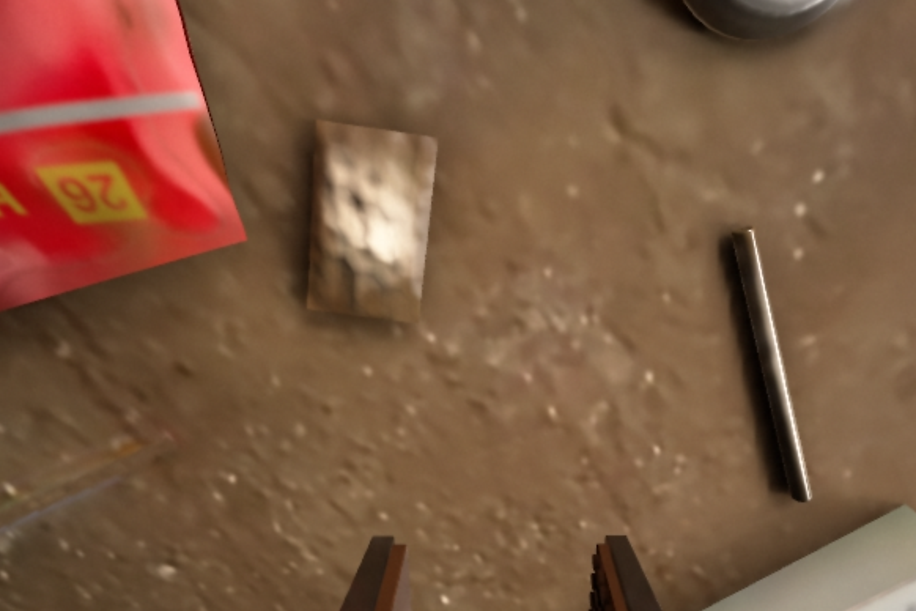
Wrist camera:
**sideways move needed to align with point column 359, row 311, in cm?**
3.7 centimetres to the left

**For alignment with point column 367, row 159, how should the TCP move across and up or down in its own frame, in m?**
0.032 metres to the left and 0.086 metres up

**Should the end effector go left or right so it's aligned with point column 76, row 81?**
Left

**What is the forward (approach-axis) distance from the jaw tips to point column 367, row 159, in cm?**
About 4.1 centimetres

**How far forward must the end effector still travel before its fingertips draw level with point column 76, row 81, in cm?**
About 1.6 centimetres

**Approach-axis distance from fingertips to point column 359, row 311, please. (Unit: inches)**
About 1.6 inches

